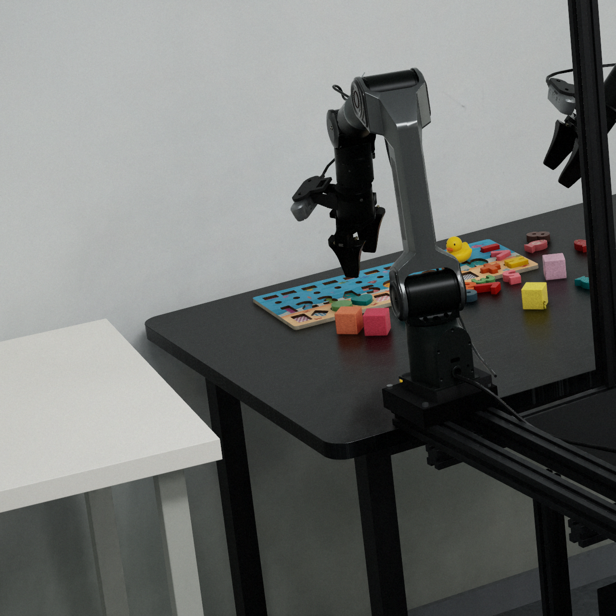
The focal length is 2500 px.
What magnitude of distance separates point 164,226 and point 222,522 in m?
0.55

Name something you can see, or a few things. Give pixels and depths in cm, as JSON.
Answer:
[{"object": "lilac cube", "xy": [557, 271], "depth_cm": 405.5}, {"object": "orange cube", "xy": [349, 314], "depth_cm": 391.0}, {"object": "yellow cube", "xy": [535, 298], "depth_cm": 392.8}, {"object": "pinkish-red cube", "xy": [378, 327], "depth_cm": 389.6}]

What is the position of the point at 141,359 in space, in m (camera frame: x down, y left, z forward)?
(0.080, 0.256, 3.835)

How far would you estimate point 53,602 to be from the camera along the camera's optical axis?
164.63 inches

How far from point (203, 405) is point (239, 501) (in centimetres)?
17.9

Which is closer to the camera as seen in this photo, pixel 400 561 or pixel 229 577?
pixel 400 561

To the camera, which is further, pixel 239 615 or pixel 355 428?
pixel 239 615

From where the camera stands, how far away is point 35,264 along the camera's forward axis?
13.160ft

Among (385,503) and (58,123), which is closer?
(385,503)

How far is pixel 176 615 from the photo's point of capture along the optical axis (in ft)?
11.82

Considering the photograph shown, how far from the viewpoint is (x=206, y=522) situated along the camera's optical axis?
4.28m

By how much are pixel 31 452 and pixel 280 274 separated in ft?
2.68

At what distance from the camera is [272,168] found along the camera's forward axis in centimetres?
416.0

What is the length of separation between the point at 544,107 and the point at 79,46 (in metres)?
0.89

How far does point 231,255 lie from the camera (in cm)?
416.7

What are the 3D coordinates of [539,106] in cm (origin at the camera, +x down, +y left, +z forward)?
(-35.3, -40.5, 436.5)

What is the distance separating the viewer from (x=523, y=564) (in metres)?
4.60

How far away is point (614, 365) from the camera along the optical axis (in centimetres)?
359.5
